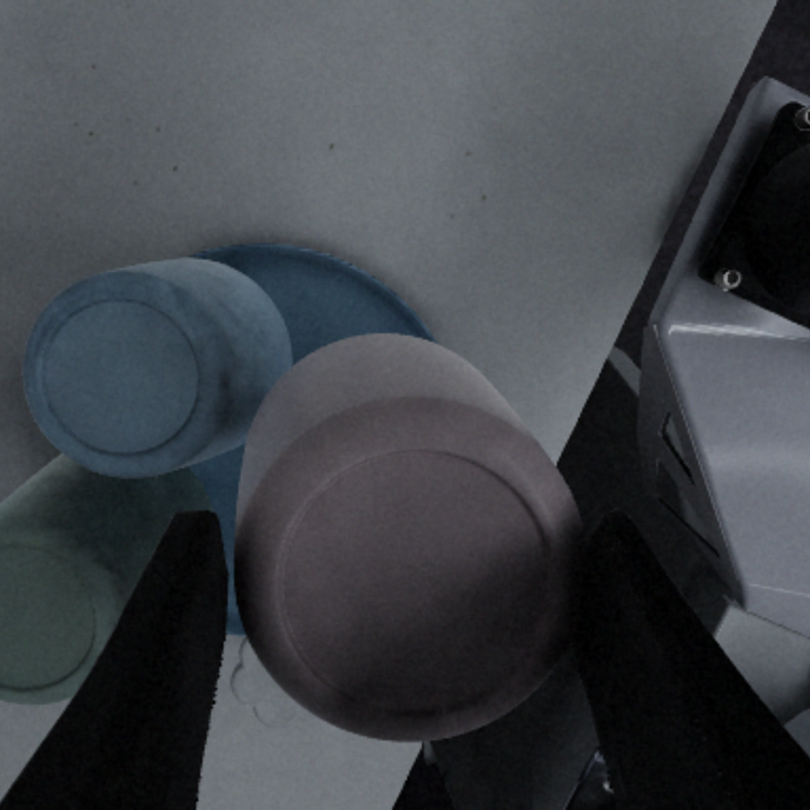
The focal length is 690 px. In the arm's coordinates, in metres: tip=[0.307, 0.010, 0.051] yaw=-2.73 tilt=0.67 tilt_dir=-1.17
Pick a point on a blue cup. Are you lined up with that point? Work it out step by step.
Blue cup: pixel (100, 340)
Going straight down, the gripper lands at: (389, 450)
Gap right in the picture ≈ -0.076 m
Gap up in the picture ≈ 0.030 m
Picture right, in the arm's axes = (cos(yaw), sin(yaw)) = (cos(-2.73), sin(-2.73)) = (-0.916, -0.400)
Picture up, in the arm's axes = (-sin(yaw), cos(yaw)) = (0.400, -0.916)
Move = gap right × picture right + gap up × picture up = -0.076 × (-0.916, -0.400) + 0.030 × (0.400, -0.916) = (0.082, 0.003) m
New position = tip + move = (0.307, 0.010) + (0.082, 0.003) = (0.389, 0.013) m
Distance to move = √(0.082² + 0.003²) = 0.082 m
Lined up (within 0.02 m)? 0.082 ≥ 0.02, so no
